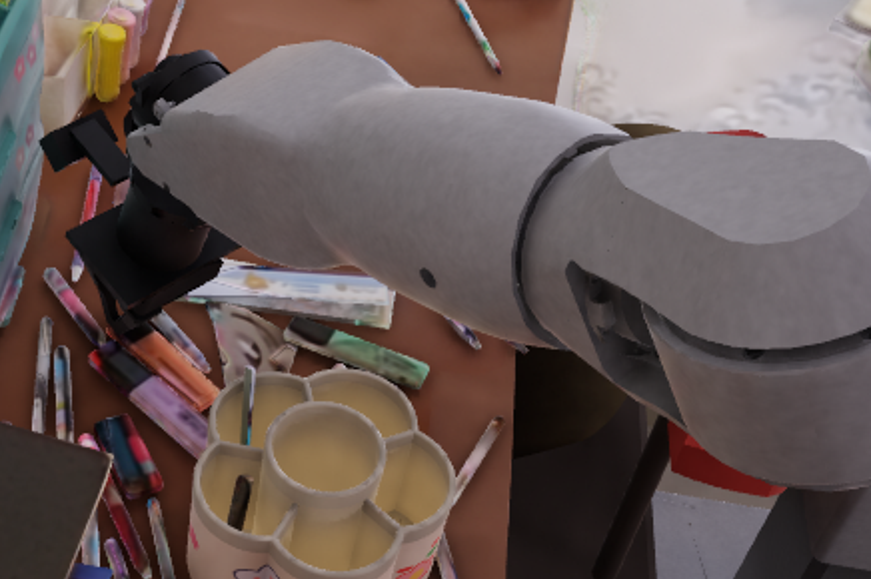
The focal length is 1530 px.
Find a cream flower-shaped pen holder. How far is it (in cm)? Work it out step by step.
Pixel: (350, 432)
Edges: (194, 472), (441, 538)
Size in the image = sqrt((441 - 194)^2 + (538 - 472)^2) = 256 px
Actual size ≈ 15.2 cm
Distance from the camera = focal length * actual size / size in the image = 1530 * 15.2 / 256 = 90.8 cm
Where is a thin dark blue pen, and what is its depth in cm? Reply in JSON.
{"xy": [164, 566], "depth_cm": 93.4}
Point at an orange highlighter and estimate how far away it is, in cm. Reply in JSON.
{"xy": [180, 366], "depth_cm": 104.4}
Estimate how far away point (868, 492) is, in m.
1.15
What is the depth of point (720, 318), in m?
0.52
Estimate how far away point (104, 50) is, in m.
1.21
